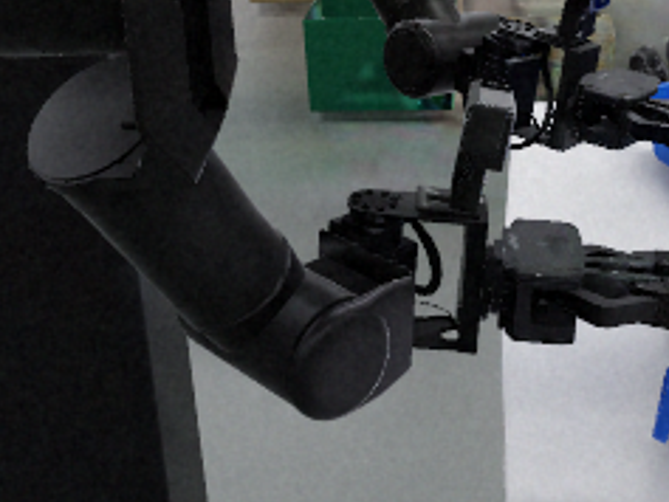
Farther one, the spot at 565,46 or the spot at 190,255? The spot at 565,46.
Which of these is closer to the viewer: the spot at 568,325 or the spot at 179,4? The closer one is the spot at 179,4.
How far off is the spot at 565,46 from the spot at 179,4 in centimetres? Roughly 62.7 cm.
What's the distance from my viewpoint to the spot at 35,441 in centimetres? It's 114.6 cm away.
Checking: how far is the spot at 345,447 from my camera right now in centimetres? The camera is 240.1 cm from the spot at 345,447.
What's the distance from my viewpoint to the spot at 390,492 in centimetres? It's about 226.1 cm away.
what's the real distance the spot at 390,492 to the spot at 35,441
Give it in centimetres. I get 119.5 cm.
